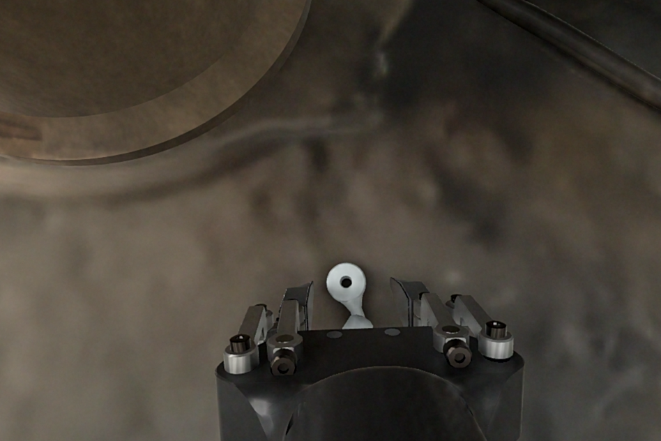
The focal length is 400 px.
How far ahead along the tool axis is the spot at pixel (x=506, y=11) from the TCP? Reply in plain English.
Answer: In the pointing direction, the distance still to close between the jaws and the spot at pixel (x=506, y=11) is 77mm.
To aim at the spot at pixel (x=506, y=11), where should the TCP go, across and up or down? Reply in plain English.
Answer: Before approaching the spot at pixel (x=506, y=11), the arm must first move 116mm to the right and 179mm up.
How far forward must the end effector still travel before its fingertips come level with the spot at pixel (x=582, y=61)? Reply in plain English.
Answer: Projected onto the approach axis, the distance from the fingertips to the spot at pixel (x=582, y=61) comes to 62mm.
